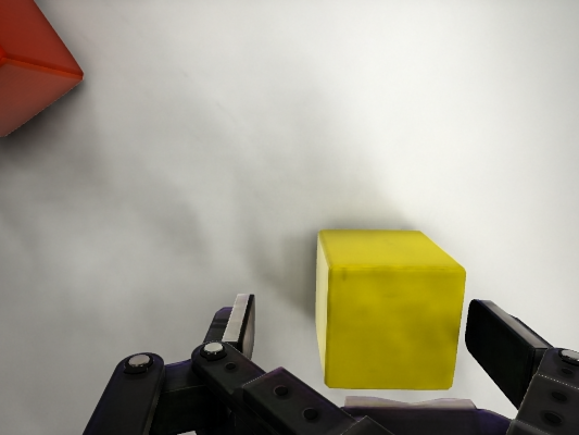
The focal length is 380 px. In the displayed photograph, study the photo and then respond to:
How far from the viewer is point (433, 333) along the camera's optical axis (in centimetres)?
13.8

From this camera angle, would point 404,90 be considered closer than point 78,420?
Yes

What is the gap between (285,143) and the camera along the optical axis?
0.172m

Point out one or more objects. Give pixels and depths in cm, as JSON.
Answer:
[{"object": "yellow cube", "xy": [372, 319], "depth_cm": 13.7}]

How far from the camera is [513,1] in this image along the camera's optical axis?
0.514 ft

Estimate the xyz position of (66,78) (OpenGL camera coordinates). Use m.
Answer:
(-0.090, 0.056, -0.156)

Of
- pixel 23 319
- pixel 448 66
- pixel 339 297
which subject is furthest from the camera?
pixel 23 319

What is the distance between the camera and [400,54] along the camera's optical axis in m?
0.162

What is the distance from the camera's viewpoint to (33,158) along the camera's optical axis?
0.177 metres

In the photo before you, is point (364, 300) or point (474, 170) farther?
point (474, 170)

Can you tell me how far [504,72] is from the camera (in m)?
0.163

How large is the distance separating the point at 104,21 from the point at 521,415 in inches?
7.68

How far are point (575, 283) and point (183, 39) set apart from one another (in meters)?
0.214

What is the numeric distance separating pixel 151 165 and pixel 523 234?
176mm

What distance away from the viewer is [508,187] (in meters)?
0.174

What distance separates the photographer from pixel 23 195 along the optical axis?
18.1cm

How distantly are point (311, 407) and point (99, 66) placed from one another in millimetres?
162

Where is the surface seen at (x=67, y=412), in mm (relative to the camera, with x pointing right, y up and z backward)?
(-120, -106, -209)
